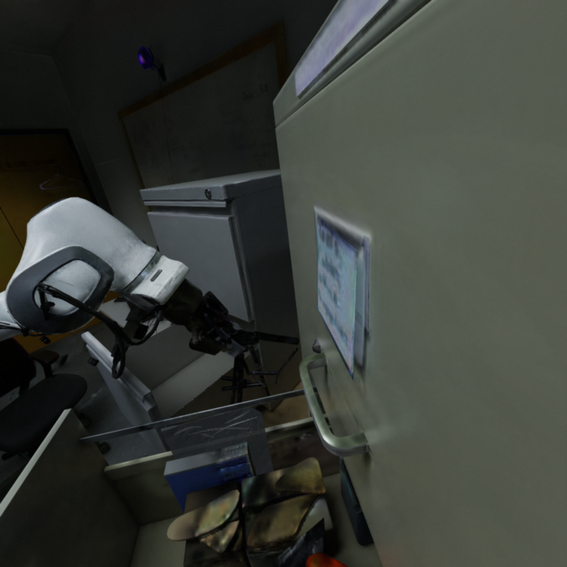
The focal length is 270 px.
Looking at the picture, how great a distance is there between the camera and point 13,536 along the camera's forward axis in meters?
0.27

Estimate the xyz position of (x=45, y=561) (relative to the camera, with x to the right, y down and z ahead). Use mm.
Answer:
(-268, 313, 299)

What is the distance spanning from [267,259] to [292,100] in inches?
19.20

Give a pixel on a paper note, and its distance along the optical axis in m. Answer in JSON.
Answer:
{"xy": [330, 285], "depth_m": 0.177}

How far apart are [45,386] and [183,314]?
1.98 m

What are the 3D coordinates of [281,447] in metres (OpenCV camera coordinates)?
(-0.004, 0.289, 0.470)

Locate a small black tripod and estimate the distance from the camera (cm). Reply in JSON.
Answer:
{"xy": [245, 338], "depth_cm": 51.5}

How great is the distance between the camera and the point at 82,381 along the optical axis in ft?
5.67

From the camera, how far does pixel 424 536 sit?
0.12 meters

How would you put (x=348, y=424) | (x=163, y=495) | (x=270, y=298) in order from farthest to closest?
(x=270, y=298), (x=163, y=495), (x=348, y=424)

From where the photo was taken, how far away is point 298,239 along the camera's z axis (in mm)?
277

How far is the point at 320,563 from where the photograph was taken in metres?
0.32

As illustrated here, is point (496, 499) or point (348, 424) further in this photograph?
point (348, 424)

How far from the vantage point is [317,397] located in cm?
46.1

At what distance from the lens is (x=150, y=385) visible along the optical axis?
2.940 ft

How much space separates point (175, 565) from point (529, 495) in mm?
603

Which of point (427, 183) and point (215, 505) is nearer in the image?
point (427, 183)

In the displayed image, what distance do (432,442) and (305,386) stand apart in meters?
0.13

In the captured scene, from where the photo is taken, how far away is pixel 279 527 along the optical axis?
15.02 inches
